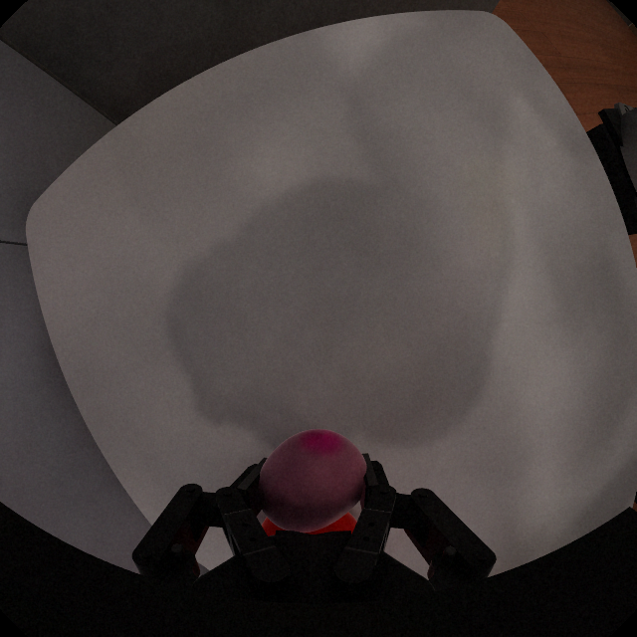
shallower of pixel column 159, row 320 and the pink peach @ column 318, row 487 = The pink peach @ column 318, row 487
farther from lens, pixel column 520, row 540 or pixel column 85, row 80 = Pixel column 85, row 80
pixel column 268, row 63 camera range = 19 centimetres
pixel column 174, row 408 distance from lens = 21 centimetres
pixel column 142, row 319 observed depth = 21 centimetres
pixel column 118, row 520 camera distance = 19 centimetres
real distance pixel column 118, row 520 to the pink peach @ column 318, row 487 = 23 centimetres
